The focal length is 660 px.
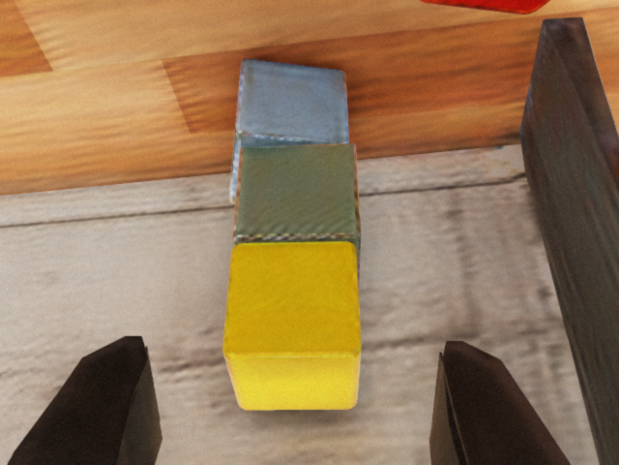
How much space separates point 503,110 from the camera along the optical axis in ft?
0.66

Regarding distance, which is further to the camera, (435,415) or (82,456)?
(435,415)

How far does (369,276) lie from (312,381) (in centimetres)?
5.3

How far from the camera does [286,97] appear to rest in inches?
6.96

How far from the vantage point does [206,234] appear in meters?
0.21

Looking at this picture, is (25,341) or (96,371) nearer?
(96,371)

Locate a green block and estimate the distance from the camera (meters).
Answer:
(270, 175), 0.163 meters

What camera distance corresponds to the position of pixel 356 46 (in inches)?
7.15

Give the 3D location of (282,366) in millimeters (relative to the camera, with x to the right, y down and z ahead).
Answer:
(-6, 28, 139)

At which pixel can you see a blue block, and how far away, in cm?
(286,118), 17.2 cm

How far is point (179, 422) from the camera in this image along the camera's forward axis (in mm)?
173

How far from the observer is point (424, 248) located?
0.19 m

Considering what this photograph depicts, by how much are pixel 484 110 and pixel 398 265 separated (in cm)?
5.4

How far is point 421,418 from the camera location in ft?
0.54

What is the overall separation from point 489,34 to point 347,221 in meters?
0.07

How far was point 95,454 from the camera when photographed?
0.320ft

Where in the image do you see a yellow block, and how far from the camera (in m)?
[306,299], 0.143 m

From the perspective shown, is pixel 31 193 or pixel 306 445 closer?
pixel 306 445

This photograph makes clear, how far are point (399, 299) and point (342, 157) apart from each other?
46 mm

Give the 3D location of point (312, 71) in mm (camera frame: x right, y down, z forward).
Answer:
(1, -45, 185)
